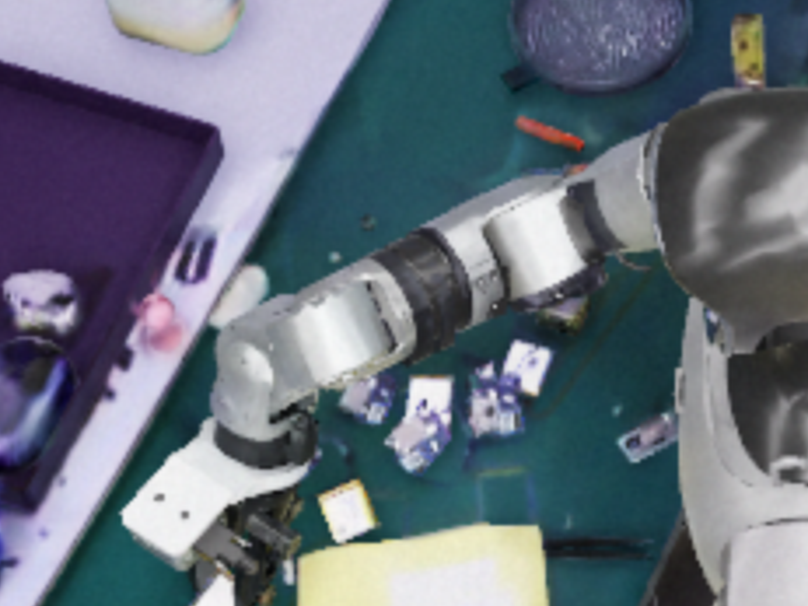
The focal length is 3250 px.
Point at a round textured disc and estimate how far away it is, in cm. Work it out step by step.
Position in the image: (631, 40)
Edge pixels: (508, 21), (691, 21)
Apparent size = 691 - 508 = 183 px
True size ~ 12.3 cm
Distance from the camera = focal length * true size / apparent size = 3250 * 12.3 / 183 = 218.4 cm
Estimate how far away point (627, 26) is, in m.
2.170
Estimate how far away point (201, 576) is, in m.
1.924
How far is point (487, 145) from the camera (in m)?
2.132
